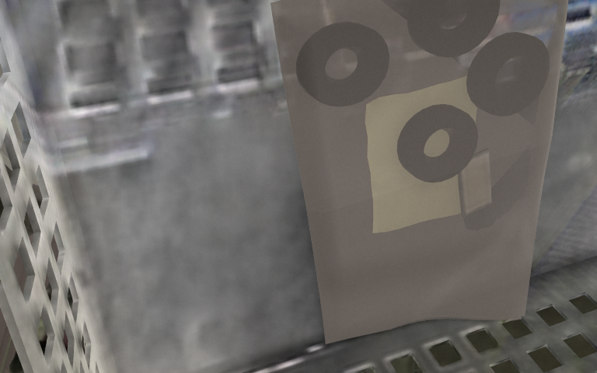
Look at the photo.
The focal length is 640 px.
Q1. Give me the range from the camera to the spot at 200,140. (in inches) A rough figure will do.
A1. It's 7 in away.

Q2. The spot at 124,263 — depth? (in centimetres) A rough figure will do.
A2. Roughly 19 cm from the viewpoint.

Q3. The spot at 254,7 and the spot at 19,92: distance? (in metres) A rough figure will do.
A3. That's roughly 0.06 m.

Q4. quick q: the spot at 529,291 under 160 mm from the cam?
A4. No

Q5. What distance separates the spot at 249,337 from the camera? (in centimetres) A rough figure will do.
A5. Maybe 22 cm.

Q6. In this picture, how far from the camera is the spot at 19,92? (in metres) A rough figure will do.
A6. Maybe 0.14 m.

